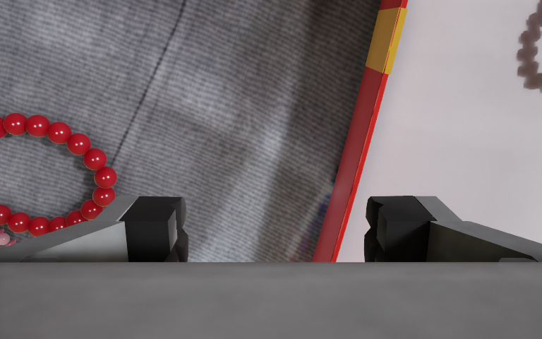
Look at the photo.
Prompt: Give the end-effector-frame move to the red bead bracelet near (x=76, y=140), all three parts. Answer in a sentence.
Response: The fingertips will meet the red bead bracelet near (x=76, y=140) after a gripper-frame move of 3.3 in to the left, 0.0 in up and 3.3 in forward.

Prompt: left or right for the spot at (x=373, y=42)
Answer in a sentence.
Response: For alignment with the spot at (x=373, y=42), the direction of travel is right.

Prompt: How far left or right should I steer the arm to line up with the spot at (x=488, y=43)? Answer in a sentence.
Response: Laterally, the spot at (x=488, y=43) lies away from the gripper tips by 3.4 in to the right.

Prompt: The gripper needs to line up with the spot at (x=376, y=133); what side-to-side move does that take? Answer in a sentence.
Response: Taken left-right from the claw, the spot at (x=376, y=133) is located 1.7 in to the right.

